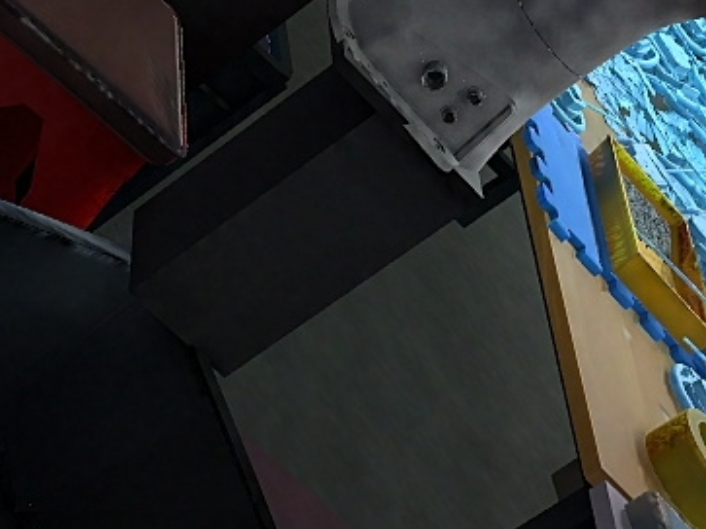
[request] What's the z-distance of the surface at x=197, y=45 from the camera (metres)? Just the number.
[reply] 2.66
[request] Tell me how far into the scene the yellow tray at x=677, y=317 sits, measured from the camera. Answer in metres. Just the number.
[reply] 2.32
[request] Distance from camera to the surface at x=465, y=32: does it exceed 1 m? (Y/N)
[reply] Y
